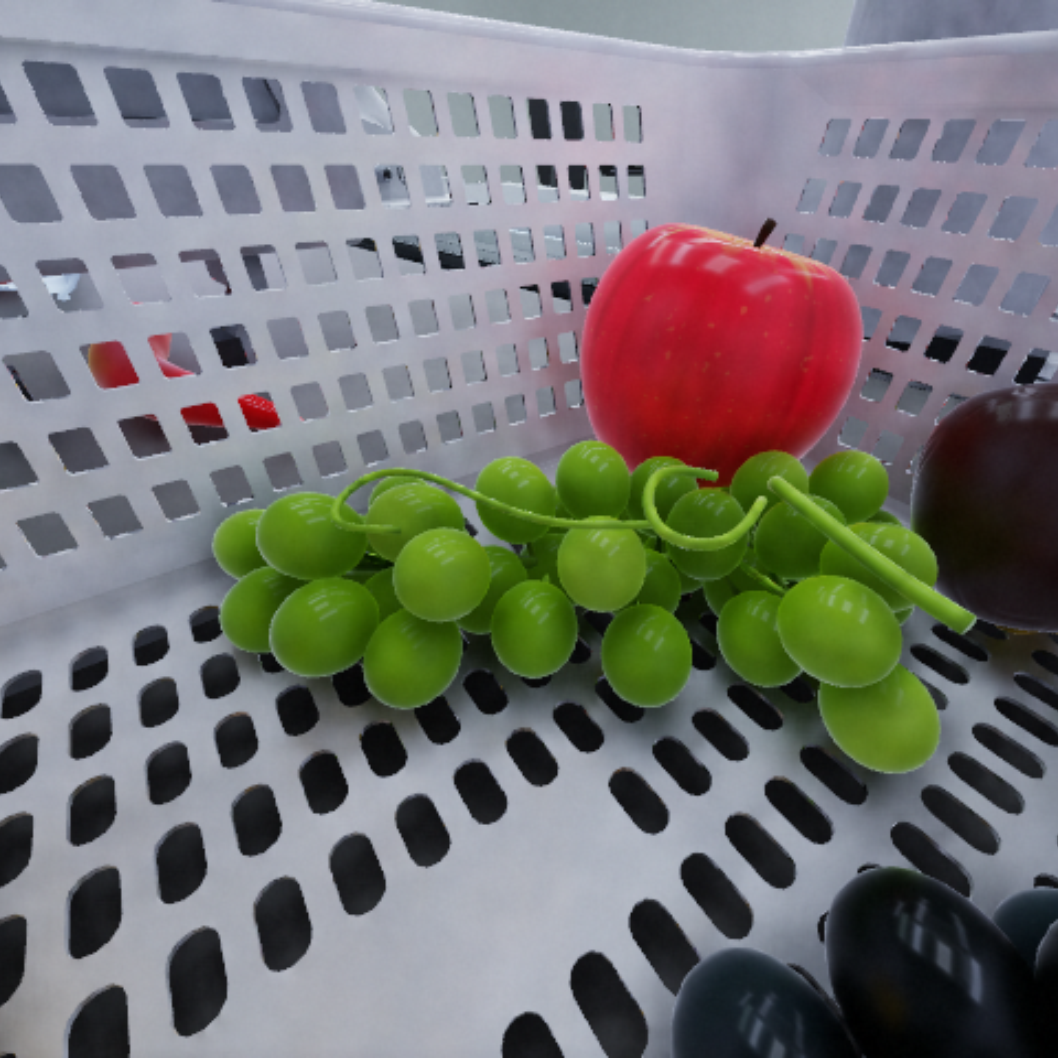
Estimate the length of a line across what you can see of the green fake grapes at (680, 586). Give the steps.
Real size ~ 12.8 cm
Edge pixels: (220, 525), (973, 625)
Size in pixels = sqrt((973 - 220)**2 + (625 - 525)**2) = 760 px
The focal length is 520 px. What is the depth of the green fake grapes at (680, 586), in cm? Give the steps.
Depth = focal length * real size / size in pixels = 520 * 12.8 / 760 = 8.8 cm
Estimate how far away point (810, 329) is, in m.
0.104
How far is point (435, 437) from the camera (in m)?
0.140
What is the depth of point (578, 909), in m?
0.069
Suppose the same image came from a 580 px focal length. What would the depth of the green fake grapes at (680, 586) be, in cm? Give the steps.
Depth = focal length * real size / size in pixels = 580 * 12.8 / 760 = 9.8 cm
